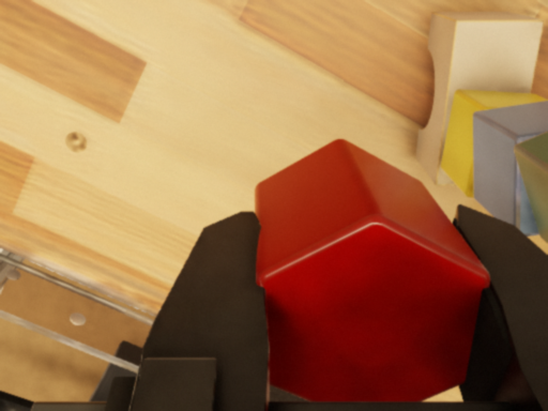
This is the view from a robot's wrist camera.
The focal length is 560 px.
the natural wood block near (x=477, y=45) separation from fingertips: 4 in
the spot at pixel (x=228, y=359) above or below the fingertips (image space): below
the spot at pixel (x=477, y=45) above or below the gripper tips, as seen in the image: above
